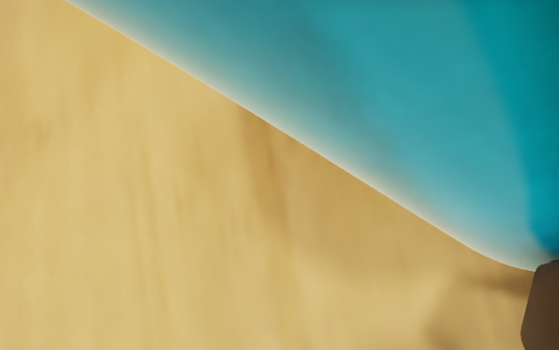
Measured from the camera, is the spot at <312, 114> farther than the spot at <382, 340>?
Answer: No.
From this vantage point, how far off is the spot at <509, 329>?
Answer: 0.134 meters.
What distance separates the spot at <308, 323> from the camera?
Answer: 0.168 meters.
Let me know the depth of the spot at <514, 122>.
Answer: 0.072 meters.
Am I right that the spot at <298, 73> is closer to the camera than the spot at <297, 214>, or not?
Answer: Yes.
